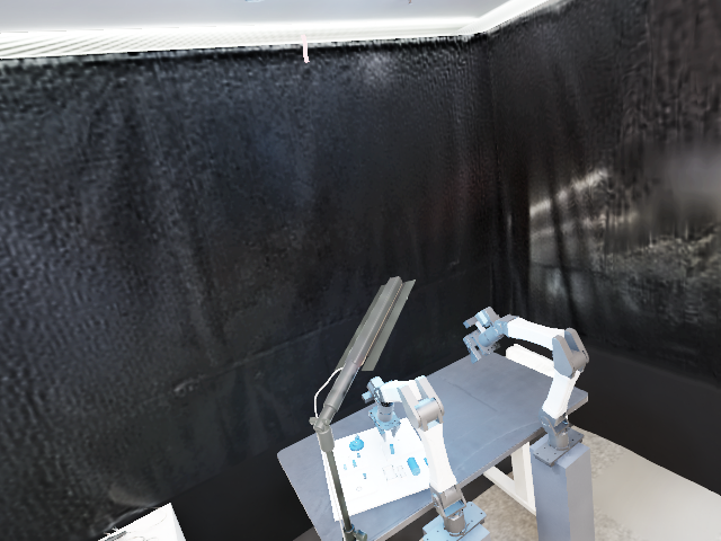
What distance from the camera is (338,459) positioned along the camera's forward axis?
1575mm

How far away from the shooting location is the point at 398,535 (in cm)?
203.9

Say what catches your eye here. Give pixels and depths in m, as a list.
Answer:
- light stand [386,304]: 1.271 m

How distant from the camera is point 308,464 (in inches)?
62.52

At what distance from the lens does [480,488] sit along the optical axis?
7.268 ft

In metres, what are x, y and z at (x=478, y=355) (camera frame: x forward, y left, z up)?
(1.577, -0.462, -0.334)

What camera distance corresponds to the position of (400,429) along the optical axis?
1670 mm

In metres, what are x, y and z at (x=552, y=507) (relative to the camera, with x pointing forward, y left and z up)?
(1.445, -0.691, -0.853)

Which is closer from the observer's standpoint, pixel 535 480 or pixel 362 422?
pixel 535 480

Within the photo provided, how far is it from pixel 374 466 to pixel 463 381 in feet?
2.11

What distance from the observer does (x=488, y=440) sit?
60.06 inches

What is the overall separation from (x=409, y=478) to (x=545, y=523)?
1.868 ft

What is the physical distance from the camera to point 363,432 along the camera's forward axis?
1703 millimetres

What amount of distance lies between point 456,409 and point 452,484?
23.28 inches

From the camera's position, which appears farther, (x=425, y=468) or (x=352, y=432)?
(x=352, y=432)

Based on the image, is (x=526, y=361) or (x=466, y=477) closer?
(x=466, y=477)

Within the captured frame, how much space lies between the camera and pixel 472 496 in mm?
2177

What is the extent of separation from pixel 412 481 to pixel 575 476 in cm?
55.2
